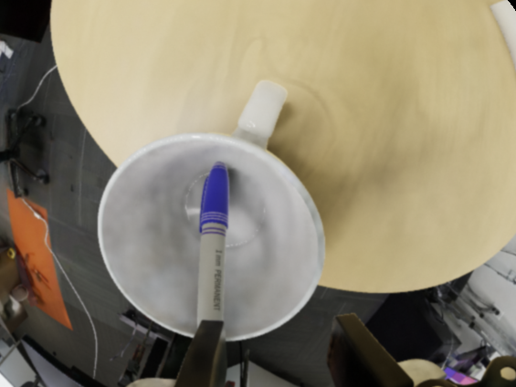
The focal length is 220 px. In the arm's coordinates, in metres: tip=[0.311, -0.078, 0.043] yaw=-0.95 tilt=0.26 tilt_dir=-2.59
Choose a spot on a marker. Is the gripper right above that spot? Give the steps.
Marker: pixel (215, 308)
Where the gripper would land: (266, 219)
Gap right in the image: about -0.029 m
Gap up in the image: about -0.026 m
Image right, in the arm's axes = (cos(yaw), sin(yaw)) = (cos(-0.95), sin(-0.95)) = (0.582, -0.813)
Image up, in the arm's axes = (-sin(yaw), cos(yaw)) = (0.813, 0.582)
Move = gap right * image right + gap up * image up = -0.029 * (0.582, -0.813) + (-0.026) * (0.813, 0.582) = (-0.038, 0.008) m
New position = tip + move = (0.311, -0.078) + (-0.038, 0.008) = (0.273, -0.070) m
Length of the move = sqrt((-0.038)^2 + 0.008^2) = 0.039 m
Lined up (within 0.02 m)? 0.039 >= 0.02, so no
